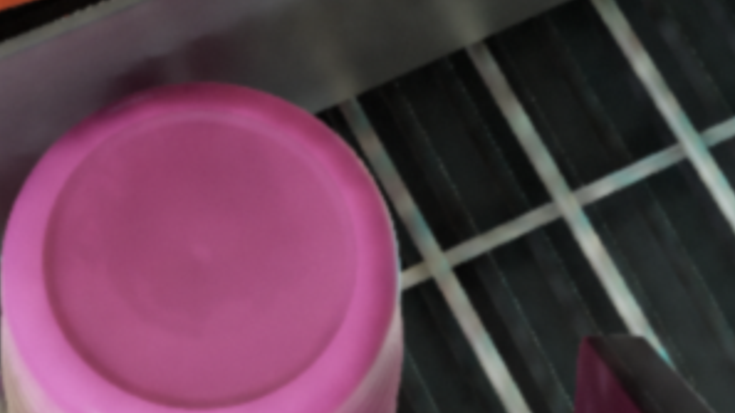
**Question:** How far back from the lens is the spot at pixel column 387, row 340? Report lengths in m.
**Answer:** 0.206 metres.

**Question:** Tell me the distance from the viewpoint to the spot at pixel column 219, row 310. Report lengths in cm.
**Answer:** 20.0 centimetres.

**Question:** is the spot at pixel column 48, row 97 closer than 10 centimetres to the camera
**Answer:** No.

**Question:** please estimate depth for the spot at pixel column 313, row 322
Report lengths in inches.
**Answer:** 7.9 inches.

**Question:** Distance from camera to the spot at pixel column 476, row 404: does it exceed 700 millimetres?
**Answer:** No.

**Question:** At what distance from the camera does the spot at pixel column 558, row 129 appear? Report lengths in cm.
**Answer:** 32.6 centimetres.

